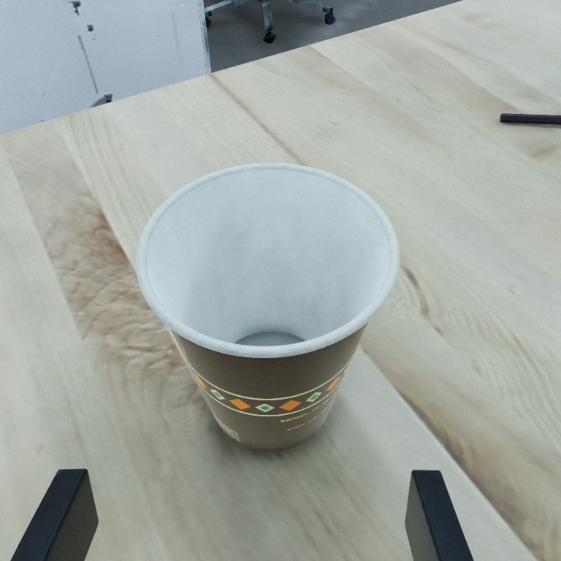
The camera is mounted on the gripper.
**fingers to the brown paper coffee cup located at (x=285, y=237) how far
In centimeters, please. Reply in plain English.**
10.2 cm in a straight line.

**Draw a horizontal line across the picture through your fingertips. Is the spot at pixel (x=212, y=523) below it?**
Yes.

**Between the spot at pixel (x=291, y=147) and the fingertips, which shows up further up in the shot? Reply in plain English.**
In the shot, the spot at pixel (x=291, y=147) appears further up.

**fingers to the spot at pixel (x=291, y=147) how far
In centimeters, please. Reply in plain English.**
28.5 cm in a straight line.

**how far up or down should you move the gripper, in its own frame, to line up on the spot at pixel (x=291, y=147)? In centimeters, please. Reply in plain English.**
Move the gripper 4.3 cm up.

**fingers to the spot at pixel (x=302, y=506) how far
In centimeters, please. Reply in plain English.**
8.4 cm in a straight line.

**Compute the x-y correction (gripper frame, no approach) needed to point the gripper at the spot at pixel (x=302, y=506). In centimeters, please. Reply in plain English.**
It's 1.7 cm right and 6.9 cm down in the gripper's frame.

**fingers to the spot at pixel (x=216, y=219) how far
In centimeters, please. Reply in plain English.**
9.8 cm in a straight line.

